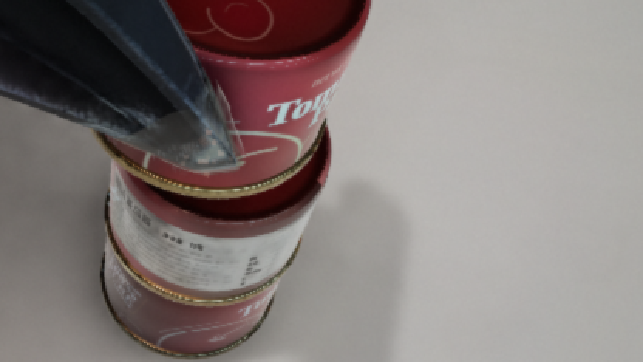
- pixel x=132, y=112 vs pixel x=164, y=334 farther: Pixel x=164, y=334.
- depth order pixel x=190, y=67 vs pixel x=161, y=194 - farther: Pixel x=161, y=194.
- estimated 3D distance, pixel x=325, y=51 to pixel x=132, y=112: 3 cm.
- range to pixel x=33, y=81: 12 cm.
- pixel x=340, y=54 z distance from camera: 13 cm.
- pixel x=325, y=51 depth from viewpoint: 13 cm.
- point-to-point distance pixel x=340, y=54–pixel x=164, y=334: 11 cm.
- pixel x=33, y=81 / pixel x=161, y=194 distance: 5 cm.
